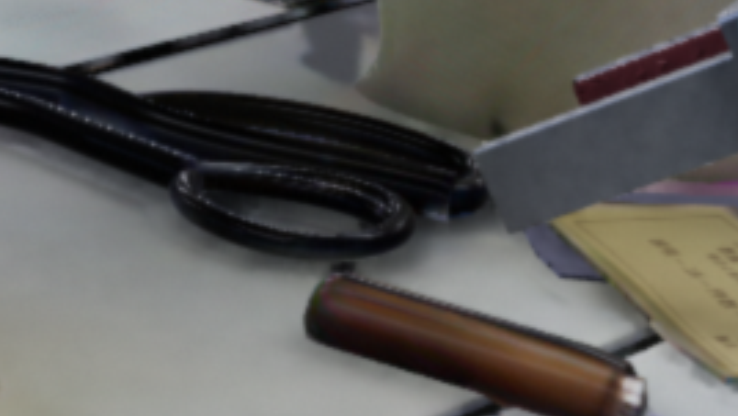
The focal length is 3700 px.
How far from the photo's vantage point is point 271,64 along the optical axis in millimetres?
908

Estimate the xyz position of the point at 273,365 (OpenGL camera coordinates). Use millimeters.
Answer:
(-19, -31, -727)

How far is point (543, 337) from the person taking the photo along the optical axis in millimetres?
725

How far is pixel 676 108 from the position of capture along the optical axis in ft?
2.270

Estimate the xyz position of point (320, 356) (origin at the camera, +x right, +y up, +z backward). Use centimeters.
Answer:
(-1.0, -2.9, -73.5)

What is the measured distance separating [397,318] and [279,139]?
0.098 m

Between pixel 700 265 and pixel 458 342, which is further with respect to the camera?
pixel 700 265

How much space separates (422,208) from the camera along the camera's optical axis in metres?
0.813

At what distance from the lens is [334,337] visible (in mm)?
738

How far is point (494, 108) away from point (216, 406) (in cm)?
19.2

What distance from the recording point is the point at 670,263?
0.803 meters

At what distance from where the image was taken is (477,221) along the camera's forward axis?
822 millimetres

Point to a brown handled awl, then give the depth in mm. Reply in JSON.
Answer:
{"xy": [370, 320], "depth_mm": 734}

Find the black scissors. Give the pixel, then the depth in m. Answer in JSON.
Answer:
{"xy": [408, 163], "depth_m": 0.816}

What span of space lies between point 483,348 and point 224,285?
0.217 feet

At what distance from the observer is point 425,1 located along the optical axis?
0.879 meters

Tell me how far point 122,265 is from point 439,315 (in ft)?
0.244
